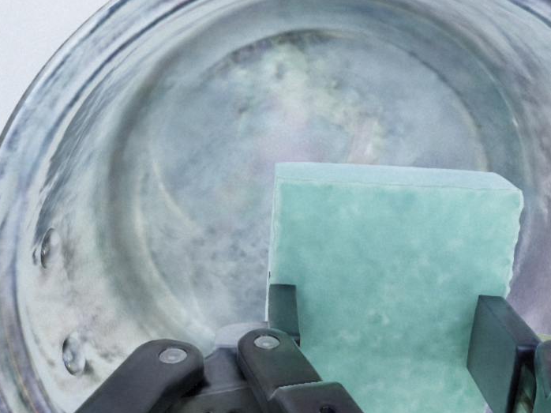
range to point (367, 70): 21.5 cm.
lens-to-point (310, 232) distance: 14.7 cm.
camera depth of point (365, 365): 15.7 cm.
